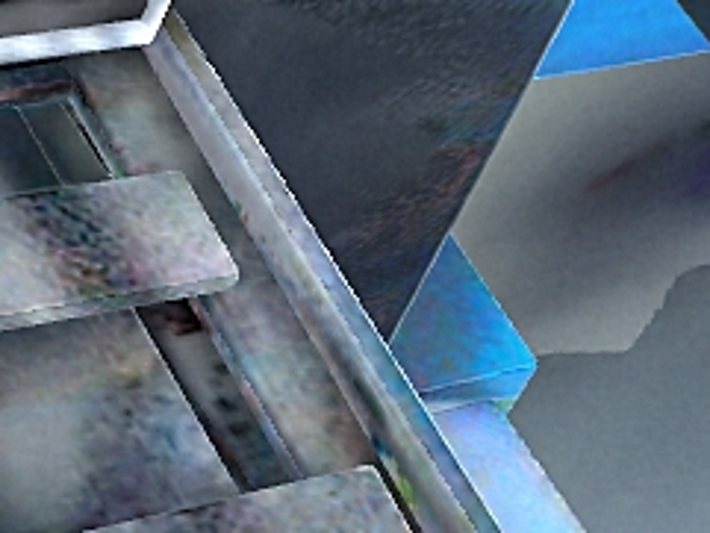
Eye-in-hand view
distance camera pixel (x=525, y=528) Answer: 16.3 inches
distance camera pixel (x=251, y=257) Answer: 10.8 inches
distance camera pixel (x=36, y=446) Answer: 9.7 inches
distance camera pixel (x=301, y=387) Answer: 10.4 inches
